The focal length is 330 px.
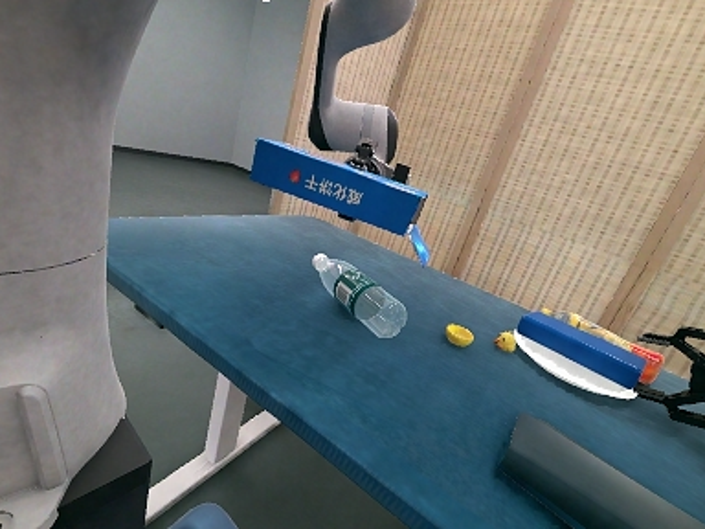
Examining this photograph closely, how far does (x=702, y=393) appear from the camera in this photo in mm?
449

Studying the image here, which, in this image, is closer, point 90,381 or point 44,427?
point 44,427

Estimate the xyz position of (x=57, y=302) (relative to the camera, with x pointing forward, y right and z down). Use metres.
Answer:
(0.182, -0.156, 0.020)

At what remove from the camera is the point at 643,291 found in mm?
918

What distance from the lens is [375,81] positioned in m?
1.183

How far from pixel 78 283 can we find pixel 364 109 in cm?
57.4

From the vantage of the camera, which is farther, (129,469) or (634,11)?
(634,11)

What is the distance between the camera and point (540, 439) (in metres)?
0.355

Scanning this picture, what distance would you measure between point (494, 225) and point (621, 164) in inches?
14.65

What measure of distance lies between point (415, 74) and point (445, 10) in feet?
0.711

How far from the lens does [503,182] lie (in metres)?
1.068

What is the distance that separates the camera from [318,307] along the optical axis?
1.768ft

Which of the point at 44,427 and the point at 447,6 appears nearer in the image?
the point at 44,427

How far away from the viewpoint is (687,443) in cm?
45.7

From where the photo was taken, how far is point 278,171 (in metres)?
0.401

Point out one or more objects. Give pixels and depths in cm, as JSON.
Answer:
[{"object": "clear water bottle", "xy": [335, 276], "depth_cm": 55.8}, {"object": "blue cookie box", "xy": [302, 182], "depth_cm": 39.5}]

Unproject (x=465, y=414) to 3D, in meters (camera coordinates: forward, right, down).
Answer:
(0.389, 0.136, 0.178)

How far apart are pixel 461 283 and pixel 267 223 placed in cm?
55.8
